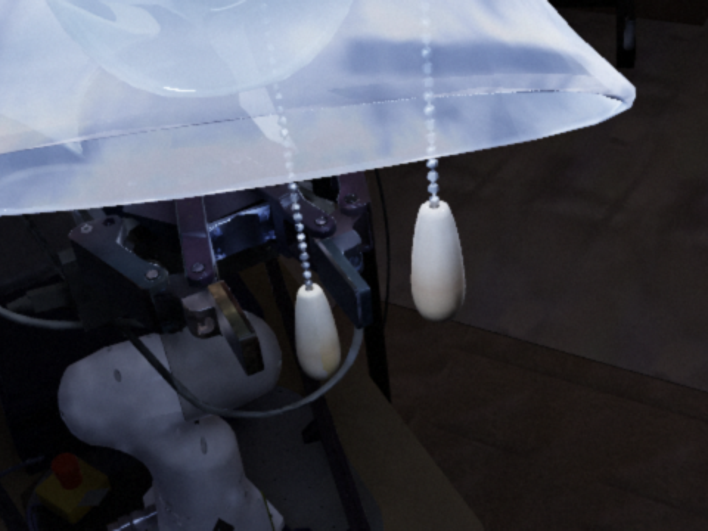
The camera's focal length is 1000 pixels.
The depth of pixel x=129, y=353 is 3.7 feet.
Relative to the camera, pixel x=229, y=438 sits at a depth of 4.0 feet.
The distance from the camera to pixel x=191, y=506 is 4.0 feet.
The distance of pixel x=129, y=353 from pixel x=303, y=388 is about 1.8 feet.
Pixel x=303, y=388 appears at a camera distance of 5.4 feet.
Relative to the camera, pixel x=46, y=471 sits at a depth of 5.1 feet.
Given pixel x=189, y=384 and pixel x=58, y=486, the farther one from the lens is pixel x=58, y=486.
